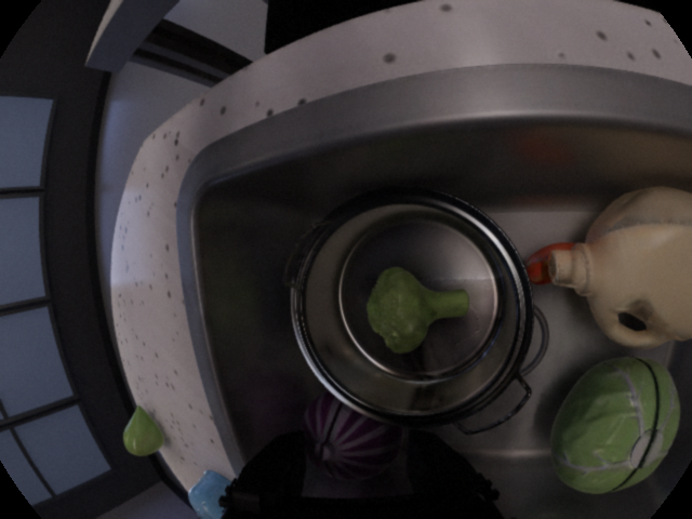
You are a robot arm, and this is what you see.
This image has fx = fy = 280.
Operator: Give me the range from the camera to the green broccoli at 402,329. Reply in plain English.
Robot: The green broccoli at 402,329 has a depth from the camera of 9.6 cm.
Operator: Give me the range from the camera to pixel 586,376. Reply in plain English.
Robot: Pixel 586,376 has a depth from the camera of 7.5 cm.
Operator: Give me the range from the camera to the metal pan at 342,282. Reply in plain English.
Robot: The metal pan at 342,282 has a depth from the camera of 14.2 cm.
